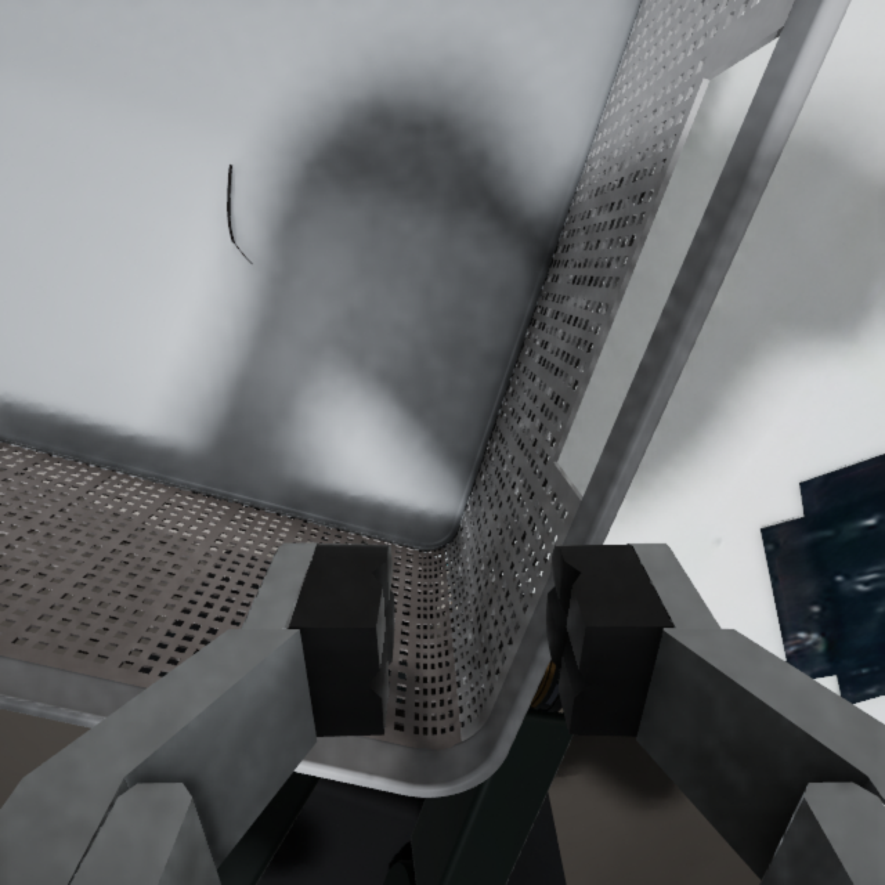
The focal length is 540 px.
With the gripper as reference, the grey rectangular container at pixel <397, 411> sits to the left.
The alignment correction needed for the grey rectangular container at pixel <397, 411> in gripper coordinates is 2.5 centimeters to the left and 4.5 centimeters down.
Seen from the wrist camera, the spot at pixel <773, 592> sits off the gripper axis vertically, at 14.6 centimeters down.
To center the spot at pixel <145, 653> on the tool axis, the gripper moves 9.9 centimeters to the left and 8.4 centimeters down.
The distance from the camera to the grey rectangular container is 24.9 centimeters.
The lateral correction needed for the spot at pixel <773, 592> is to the right.
